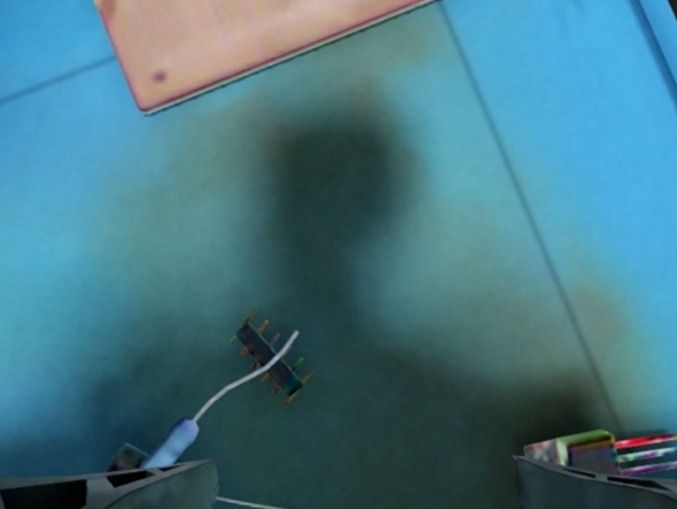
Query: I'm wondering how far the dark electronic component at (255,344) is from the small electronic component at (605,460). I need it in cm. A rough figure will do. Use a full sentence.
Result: The straight-line distance between the small electronic component at (605,460) and the dark electronic component at (255,344) is 7 centimeters.
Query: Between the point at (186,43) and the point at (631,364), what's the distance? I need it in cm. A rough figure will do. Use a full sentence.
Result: The point at (186,43) and the point at (631,364) are 11 centimeters apart.
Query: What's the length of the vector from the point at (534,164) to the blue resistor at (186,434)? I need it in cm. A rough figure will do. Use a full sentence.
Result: The point at (534,164) and the blue resistor at (186,434) are 8 centimeters apart.
